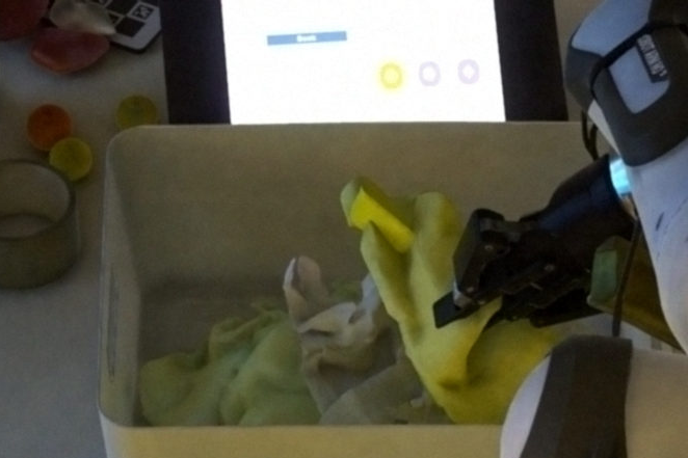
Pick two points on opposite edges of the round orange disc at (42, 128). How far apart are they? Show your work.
True size ≈ 3.5 cm
Edge pixels: (28, 138), (68, 113)
Apparent size = √((68 - 28)² + (138 - 113)²) = 47 px
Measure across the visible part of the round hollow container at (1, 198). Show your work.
True size ≈ 10.0 cm
Edge pixels: (30, 159), (30, 288)
Apparent size = 288 - 159 = 129 px
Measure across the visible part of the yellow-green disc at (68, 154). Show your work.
True size ≈ 3.2 cm
Edge pixels: (55, 144), (88, 170)
Apparent size = √((88 - 55)² + (170 - 144)²) = 42 px
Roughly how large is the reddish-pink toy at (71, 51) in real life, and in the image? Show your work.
True size ≈ 5.4 cm
Edge pixels: (31, 46), (99, 56)
Apparent size = √((99 - 31)² + (56 - 46)²) = 69 px
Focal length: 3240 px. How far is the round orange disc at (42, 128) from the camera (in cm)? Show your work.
Distance from the camera = focal length · true size / apparent size = 3240 · 3.5 / 47 = 241.3 cm
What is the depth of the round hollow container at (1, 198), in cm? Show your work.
Distance from the camera = focal length · true size / apparent size = 3240 · 10.0 / 129 = 251.2 cm
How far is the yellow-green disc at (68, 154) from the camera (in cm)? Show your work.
Distance from the camera = focal length · true size / apparent size = 3240 · 3.2 / 42 = 246.9 cm
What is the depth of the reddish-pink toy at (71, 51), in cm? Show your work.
Distance from the camera = focal length · true size / apparent size = 3240 · 5.4 / 69 = 253.6 cm
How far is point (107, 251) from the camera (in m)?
2.221
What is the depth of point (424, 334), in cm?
214.5
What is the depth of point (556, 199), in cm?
206.0
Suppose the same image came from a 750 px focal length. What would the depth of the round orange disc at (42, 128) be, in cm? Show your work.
Distance from the camera = focal length · true size / apparent size = 750 · 3.5 / 47 = 55.9 cm
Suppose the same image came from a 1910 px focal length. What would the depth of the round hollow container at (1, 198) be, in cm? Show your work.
Distance from the camera = focal length · true size / apparent size = 1910 · 10.0 / 129 = 148.1 cm
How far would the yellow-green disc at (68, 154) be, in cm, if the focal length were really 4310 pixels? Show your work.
Distance from the camera = focal length · true size / apparent size = 4310 · 3.2 / 42 = 328.4 cm
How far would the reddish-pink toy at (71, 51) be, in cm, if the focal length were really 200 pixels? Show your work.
Distance from the camera = focal length · true size / apparent size = 200 · 5.4 / 69 = 15.7 cm
